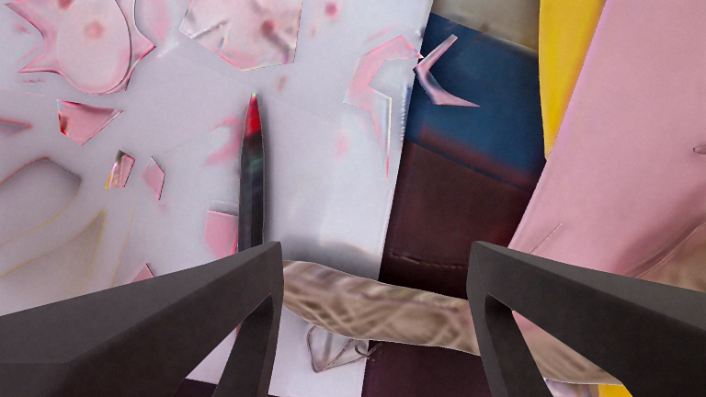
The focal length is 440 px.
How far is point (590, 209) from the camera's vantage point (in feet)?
0.636

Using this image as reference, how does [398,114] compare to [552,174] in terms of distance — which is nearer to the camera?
[552,174]

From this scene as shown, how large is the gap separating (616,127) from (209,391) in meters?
0.228

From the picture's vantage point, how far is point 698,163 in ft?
0.670

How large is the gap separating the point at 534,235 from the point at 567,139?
1.71 inches

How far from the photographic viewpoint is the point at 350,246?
215mm

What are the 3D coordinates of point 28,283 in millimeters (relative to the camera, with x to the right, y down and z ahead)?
(-161, 42, 218)

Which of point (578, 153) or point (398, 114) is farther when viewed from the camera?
point (398, 114)

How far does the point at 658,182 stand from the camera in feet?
0.659

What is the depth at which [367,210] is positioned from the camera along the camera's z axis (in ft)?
0.702

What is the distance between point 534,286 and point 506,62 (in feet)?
0.584

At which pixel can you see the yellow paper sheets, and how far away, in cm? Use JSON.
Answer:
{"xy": [563, 37], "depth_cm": 18.6}

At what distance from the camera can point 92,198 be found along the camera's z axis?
0.709 feet

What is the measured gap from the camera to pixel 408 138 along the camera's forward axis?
0.729 ft

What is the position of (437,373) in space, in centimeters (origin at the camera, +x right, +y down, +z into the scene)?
(4.1, 8.6, 21.6)

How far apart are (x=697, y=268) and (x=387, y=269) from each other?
5.05 inches

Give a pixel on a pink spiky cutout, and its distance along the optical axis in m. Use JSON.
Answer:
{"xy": [84, 56], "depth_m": 0.210}

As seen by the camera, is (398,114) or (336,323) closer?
(336,323)

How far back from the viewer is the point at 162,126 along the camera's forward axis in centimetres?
21.5

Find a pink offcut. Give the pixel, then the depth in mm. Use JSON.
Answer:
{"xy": [427, 84], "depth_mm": 210}
